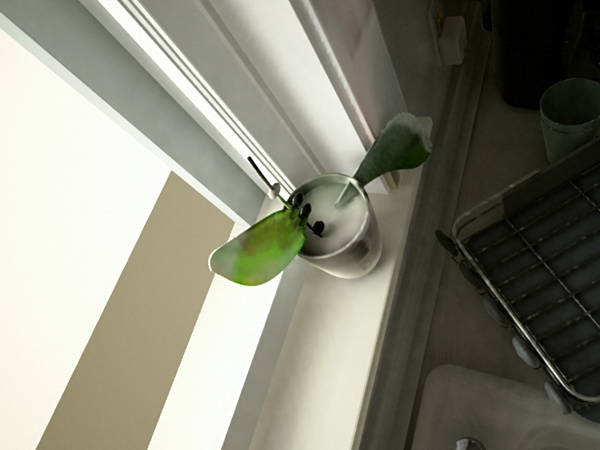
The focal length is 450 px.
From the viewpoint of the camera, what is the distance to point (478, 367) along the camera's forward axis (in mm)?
674

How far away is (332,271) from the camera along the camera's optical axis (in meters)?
0.478

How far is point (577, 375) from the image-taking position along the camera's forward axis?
574 millimetres

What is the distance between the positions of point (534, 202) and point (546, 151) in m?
0.131

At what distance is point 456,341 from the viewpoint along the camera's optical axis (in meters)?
0.702

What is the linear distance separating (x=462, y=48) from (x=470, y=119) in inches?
7.67

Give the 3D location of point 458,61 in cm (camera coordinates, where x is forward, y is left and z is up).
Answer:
(70.9, -25.7, 26.6)

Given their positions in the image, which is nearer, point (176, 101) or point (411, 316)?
point (176, 101)

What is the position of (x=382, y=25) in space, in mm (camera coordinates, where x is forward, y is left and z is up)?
(506, -96, 231)

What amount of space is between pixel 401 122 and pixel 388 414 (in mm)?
417

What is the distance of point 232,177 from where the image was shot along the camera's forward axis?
1.864ft

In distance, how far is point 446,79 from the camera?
786 millimetres

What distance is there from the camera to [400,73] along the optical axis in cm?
57.6

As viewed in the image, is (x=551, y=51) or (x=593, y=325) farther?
(x=551, y=51)

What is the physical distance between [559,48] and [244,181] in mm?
537

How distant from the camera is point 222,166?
1.804 ft

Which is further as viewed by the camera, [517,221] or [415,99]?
[517,221]
